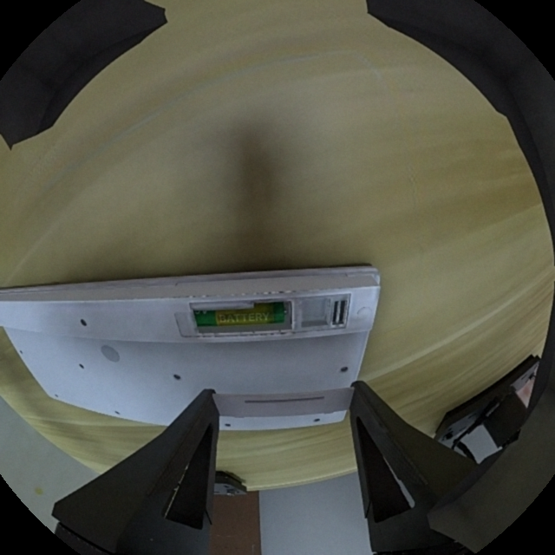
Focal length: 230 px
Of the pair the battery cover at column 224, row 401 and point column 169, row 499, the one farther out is point column 169, row 499.
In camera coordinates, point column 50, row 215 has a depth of 0.08 metres.
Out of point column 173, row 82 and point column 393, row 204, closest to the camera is point column 173, row 82.
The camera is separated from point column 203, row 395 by 0.08 metres.
